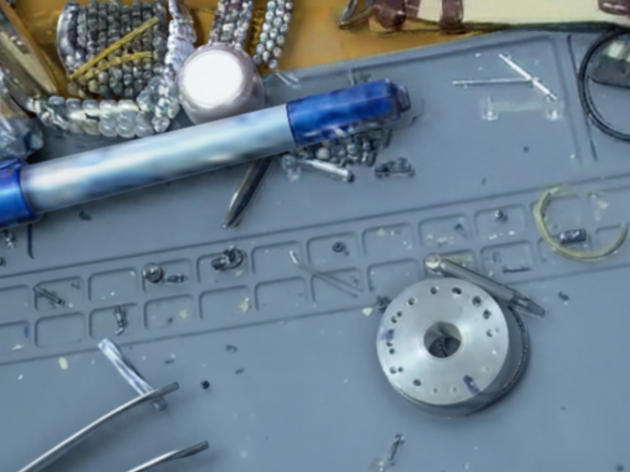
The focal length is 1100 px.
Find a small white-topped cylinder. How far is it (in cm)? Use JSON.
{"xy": [220, 67], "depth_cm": 29.5}
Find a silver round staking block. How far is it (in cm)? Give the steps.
Pixel: (423, 322)
Edges: (414, 283), (475, 407)
Span in pixels = √((475 − 414)² + (407 − 283)²) = 138 px
True span ≈ 3.4 cm
Distance = focal length × true span / span in pixels = 1100 × 3.4 / 138 = 27.1 cm
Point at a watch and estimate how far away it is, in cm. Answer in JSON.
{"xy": [18, 66], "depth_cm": 29.0}
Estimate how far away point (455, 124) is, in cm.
30.1
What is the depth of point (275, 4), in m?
0.314
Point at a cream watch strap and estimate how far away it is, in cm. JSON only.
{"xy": [566, 2], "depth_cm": 30.3}
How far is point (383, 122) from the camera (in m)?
0.289
